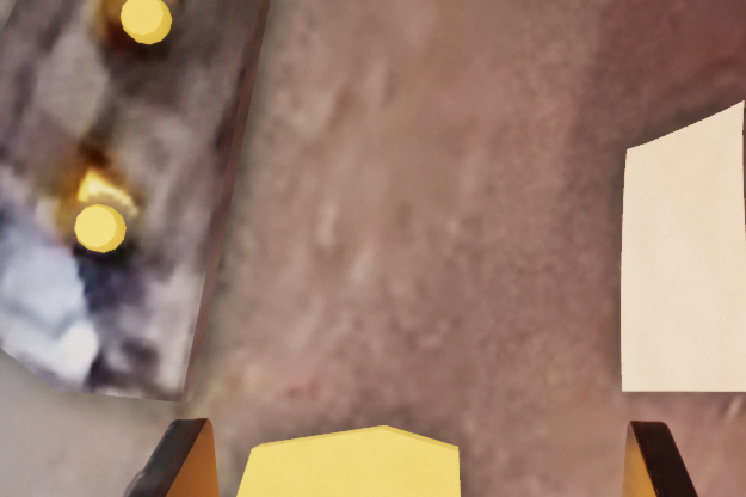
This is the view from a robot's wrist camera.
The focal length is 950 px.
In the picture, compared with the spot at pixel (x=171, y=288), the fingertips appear lower.
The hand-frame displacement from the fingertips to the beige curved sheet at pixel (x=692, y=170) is 85 millimetres right, 17 millimetres up and 155 millimetres forward.
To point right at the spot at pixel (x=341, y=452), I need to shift 31 millimetres left and 67 millimetres down.
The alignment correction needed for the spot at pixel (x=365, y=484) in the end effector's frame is 23 millimetres left and 77 millimetres down.
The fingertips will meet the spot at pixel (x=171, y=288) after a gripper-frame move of 86 millimetres left, 16 millimetres down and 130 millimetres forward.
